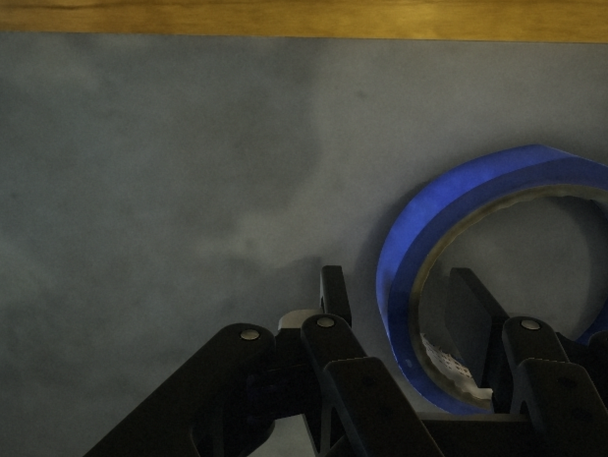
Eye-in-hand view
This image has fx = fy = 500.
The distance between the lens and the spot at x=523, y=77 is 15.9 cm.
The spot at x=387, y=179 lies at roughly 17.0 cm from the camera.
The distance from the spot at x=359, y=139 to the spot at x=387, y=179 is 1.7 cm.
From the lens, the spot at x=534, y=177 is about 14.5 cm away.
